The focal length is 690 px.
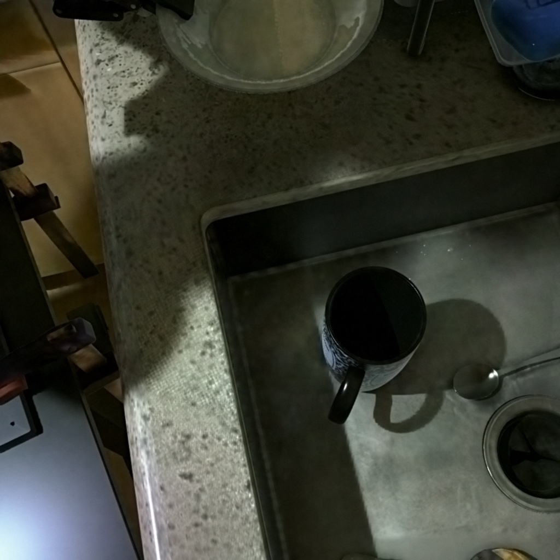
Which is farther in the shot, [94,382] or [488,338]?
[488,338]

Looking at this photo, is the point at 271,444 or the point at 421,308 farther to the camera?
the point at 271,444

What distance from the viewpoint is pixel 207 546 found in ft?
1.701

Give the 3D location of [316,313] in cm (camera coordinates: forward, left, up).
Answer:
(74.6, -4.0, -3.6)

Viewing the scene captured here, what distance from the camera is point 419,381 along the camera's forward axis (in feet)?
2.336

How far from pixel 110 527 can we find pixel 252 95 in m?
0.413

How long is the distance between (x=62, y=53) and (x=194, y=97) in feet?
1.057

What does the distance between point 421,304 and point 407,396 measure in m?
0.159

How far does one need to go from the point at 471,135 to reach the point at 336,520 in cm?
38.8

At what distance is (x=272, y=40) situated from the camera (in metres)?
0.581

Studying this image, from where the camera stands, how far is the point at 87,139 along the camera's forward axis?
107.1cm

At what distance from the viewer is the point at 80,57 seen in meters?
0.714

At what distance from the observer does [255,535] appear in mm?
519

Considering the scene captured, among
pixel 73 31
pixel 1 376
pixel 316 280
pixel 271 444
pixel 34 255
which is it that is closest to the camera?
pixel 1 376

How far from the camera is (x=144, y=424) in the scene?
1.828 ft

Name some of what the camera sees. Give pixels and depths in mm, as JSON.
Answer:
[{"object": "spoon", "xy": [483, 377], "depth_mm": 707}, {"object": "mug-shaped container", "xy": [391, 320], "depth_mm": 671}]

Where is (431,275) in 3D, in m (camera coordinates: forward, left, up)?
(0.753, -0.167, 0.005)

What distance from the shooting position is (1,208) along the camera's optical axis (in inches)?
25.81
